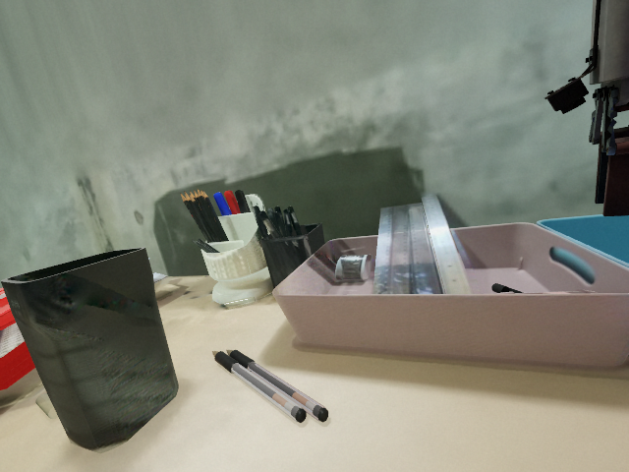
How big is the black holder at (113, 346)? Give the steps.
Real size ~ 16.1 cm
Opposite edges: (72, 260), (122, 444)
Apparent size = sqrt((122 - 72)**2 + (444 - 260)**2) = 191 px
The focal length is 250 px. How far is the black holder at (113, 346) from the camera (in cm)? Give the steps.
Distance from the camera = focal length * real size / apparent size = 250 * 16.1 / 191 = 21.1 cm
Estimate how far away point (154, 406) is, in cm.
21.7
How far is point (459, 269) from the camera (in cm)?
30.8
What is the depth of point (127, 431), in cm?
19.7
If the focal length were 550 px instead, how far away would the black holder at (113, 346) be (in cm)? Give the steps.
Distance from the camera = focal length * real size / apparent size = 550 * 16.1 / 191 = 46.4 cm
